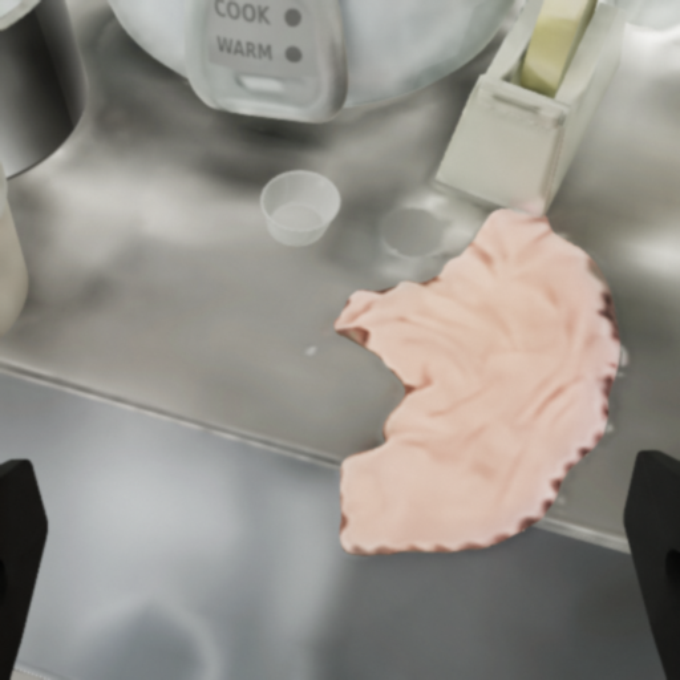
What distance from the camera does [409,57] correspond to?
0.509m

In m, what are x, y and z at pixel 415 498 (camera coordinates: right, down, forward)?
(0.040, 0.085, 0.408)

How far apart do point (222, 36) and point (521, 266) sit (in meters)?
0.235

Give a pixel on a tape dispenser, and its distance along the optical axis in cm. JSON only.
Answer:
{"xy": [504, 160], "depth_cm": 50.3}

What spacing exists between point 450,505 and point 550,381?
9.9 centimetres

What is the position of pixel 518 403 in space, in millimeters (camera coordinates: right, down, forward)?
(104, 37, 444)

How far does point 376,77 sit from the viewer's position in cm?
51.6

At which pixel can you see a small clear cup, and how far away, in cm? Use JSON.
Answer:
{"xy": [292, 210], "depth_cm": 52.0}

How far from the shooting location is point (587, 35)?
0.524 metres

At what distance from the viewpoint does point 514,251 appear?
0.501m

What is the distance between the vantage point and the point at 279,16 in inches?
17.63

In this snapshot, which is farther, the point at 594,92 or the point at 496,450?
the point at 594,92

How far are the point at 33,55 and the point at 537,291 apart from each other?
34.8 centimetres

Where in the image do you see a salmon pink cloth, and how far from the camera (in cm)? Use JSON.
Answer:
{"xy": [484, 367], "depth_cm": 45.7}

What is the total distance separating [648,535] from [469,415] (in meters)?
0.332

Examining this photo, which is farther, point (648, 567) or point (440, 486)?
point (440, 486)

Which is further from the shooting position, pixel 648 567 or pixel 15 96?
pixel 15 96

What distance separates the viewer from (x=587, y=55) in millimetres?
517

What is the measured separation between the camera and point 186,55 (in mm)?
483

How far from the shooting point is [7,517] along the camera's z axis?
0.104 m
